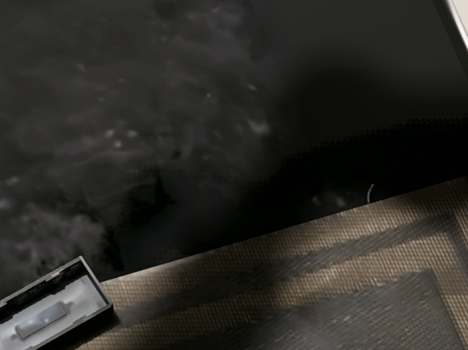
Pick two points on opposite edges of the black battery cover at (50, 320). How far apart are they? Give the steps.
True size ≈ 3.5 cm
Endpoints: (30, 284), (62, 340)
Size in pixels = √((62 − 30)² + (340 − 284)²) = 64 px
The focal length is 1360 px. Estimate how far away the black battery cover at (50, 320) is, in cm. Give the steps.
Depth = focal length × true size ÷ size in pixels = 1360 × 3.5 ÷ 64 = 74.4 cm
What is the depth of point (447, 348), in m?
0.70
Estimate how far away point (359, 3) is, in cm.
80.6
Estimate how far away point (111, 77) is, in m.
0.79
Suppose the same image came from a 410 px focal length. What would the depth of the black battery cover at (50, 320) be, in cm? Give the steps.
Depth = focal length × true size ÷ size in pixels = 410 × 3.5 ÷ 64 = 22.4 cm
